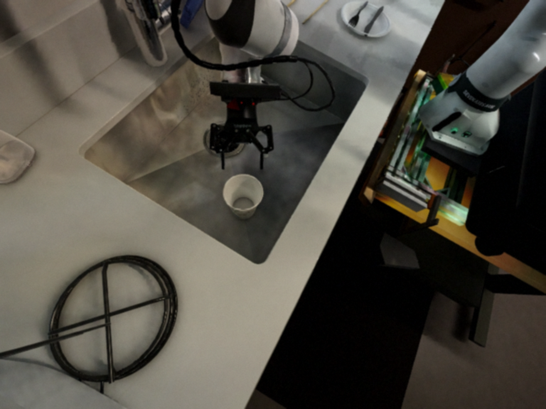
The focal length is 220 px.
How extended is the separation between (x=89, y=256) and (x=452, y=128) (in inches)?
35.11

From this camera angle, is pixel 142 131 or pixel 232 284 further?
pixel 142 131

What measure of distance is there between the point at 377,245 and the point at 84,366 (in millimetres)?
671

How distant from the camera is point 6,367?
0.882ft

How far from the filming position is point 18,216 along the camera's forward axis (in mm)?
364

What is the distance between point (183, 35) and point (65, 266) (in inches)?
22.08

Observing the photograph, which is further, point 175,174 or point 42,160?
point 175,174

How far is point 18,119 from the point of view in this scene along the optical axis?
1.304 feet

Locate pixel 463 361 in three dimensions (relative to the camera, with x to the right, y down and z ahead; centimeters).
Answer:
(102.9, 85.2, 119.7)

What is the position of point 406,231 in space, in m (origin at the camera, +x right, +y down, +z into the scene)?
(0.401, 0.080, 0.666)

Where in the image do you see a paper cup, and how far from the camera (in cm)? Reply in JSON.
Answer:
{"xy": [239, 194], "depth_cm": 58.0}

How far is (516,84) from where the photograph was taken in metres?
0.494

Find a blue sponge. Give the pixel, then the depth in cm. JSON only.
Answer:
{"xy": [189, 7], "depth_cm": 50.7}

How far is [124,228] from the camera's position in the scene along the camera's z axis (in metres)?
0.379

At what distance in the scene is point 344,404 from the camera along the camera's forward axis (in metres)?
1.058

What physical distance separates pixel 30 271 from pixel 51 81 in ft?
1.121

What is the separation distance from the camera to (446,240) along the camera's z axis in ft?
3.945

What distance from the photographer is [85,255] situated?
0.358 meters

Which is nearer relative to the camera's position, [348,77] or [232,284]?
[232,284]
